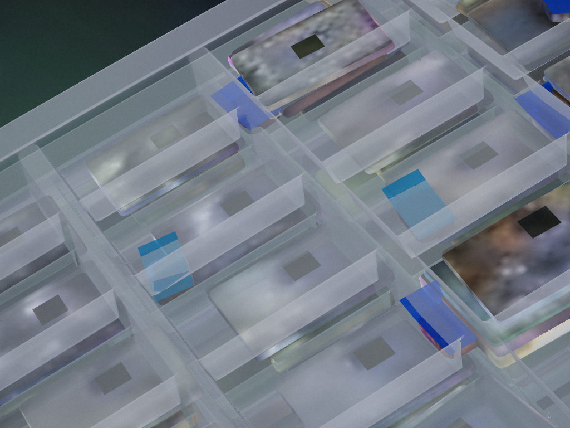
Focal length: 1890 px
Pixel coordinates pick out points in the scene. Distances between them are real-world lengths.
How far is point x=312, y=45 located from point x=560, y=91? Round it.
~8 centimetres
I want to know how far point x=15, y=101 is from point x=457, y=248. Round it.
~22 centimetres
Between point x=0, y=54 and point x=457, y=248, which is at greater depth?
point x=0, y=54
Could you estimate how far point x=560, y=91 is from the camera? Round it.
~45 centimetres
